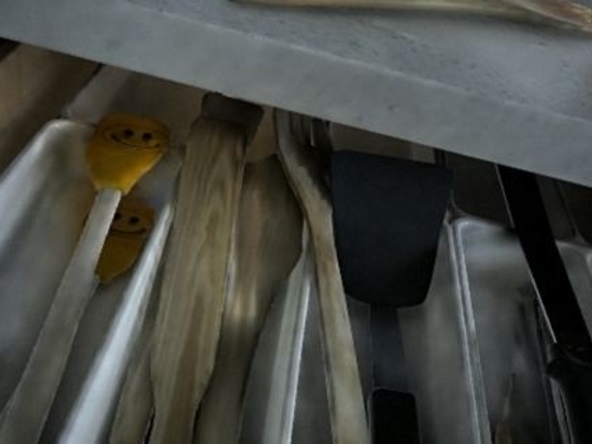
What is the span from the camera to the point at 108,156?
1.348ft

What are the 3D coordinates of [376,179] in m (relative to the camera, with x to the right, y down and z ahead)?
(0.053, -0.028, 0.428)

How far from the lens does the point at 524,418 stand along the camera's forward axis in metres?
0.39

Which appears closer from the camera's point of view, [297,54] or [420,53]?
[297,54]

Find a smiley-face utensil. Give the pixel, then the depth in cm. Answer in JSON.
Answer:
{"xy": [126, 153], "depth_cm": 41.7}

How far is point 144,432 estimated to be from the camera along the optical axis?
0.31 metres

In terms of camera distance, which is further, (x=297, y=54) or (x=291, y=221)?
(x=291, y=221)

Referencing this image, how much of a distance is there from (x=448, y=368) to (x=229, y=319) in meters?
0.12

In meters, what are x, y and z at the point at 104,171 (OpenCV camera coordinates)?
(-0.120, -0.032, 0.401)

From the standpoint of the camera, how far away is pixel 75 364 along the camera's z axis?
1.122ft

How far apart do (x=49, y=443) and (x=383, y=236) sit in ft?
0.76

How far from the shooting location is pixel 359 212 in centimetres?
42.3

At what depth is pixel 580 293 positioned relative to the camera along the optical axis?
0.44m

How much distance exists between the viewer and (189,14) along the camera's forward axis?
0.34 metres

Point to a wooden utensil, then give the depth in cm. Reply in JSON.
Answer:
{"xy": [308, 160], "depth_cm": 44.4}

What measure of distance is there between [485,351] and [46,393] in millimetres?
267

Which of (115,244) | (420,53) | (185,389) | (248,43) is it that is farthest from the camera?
(115,244)

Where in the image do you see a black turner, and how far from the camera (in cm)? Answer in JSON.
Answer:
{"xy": [387, 211], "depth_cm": 42.7}

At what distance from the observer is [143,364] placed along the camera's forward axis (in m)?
0.33

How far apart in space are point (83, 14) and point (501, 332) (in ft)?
1.07
